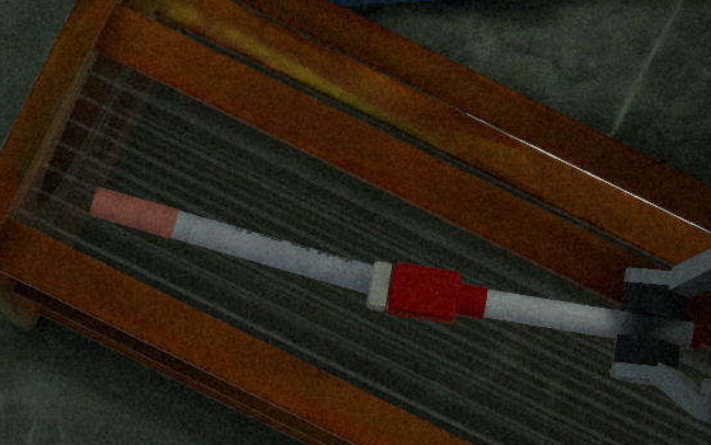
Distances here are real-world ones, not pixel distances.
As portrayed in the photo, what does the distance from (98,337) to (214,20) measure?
18.4cm

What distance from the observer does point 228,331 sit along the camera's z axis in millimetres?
1038

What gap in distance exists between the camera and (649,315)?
39.85 inches

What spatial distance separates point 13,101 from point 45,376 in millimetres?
126

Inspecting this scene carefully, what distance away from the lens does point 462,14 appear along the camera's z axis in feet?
4.450

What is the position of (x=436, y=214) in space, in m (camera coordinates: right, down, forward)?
(0.029, -0.003, 1.048)

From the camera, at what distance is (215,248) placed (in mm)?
1040

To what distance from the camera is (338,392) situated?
40.85 inches

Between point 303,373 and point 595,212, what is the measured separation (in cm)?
19.5

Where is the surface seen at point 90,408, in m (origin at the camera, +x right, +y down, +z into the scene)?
(-0.119, 0.084, 1.328)

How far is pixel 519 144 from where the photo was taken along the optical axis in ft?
3.895

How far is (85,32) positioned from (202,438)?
0.338 meters

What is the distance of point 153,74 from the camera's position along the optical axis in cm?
104.7

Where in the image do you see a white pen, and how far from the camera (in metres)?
[330,272], 1.038 metres

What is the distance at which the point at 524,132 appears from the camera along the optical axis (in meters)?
1.325

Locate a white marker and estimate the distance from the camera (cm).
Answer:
[597,317], 100.9 cm
